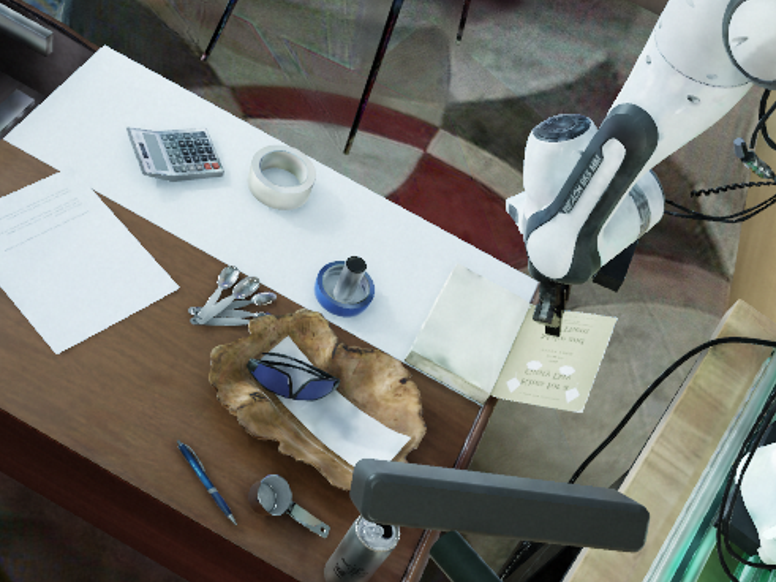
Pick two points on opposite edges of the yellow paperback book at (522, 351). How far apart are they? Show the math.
True size ≈ 26.8 cm
Edges: (426, 318), (595, 377)
Size in the image = √((595 − 426)² + (377 − 318)²) = 179 px
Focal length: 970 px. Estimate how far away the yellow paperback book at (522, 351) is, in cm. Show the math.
Depth = focal length × true size / size in the image = 970 × 26.8 / 179 = 145.2 cm
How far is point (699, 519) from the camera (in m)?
1.045
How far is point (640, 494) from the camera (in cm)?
108.6
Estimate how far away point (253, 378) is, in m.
1.379
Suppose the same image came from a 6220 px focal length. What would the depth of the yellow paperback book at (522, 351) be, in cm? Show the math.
Depth = focal length × true size / size in the image = 6220 × 26.8 / 179 = 931.3 cm
